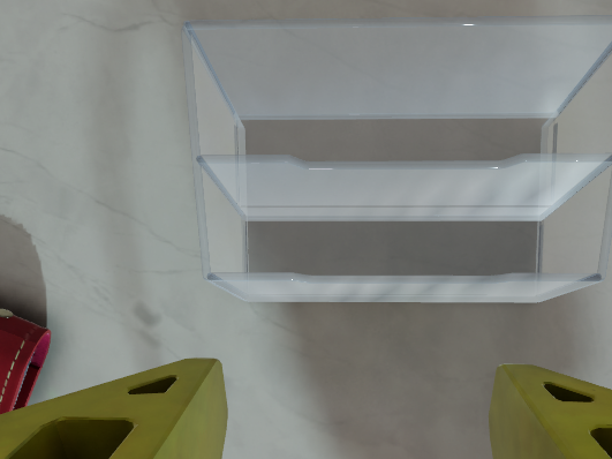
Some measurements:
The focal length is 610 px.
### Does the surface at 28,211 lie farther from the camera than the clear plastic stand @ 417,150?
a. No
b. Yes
b.

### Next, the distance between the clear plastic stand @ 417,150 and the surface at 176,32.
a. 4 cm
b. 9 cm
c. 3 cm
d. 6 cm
b.

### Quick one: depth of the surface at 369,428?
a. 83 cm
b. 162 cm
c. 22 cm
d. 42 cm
c.

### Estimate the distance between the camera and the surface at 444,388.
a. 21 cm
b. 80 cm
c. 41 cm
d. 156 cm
a.

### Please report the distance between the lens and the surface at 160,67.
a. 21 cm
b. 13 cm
a.

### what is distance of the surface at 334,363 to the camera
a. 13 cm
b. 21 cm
b.

